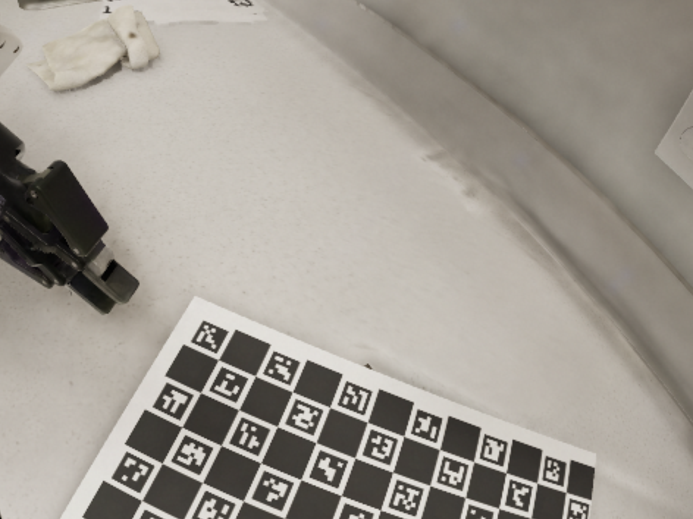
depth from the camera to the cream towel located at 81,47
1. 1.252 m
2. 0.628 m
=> 2
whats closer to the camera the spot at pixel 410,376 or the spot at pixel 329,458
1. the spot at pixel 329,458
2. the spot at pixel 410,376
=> 1
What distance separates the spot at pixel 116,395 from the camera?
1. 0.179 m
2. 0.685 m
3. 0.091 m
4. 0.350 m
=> 4
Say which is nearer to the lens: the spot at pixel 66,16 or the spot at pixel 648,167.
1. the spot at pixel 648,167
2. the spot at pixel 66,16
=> 1
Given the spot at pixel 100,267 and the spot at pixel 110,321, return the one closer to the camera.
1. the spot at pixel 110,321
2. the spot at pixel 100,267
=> 2
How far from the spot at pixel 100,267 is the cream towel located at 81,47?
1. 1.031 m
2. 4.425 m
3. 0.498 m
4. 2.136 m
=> 3
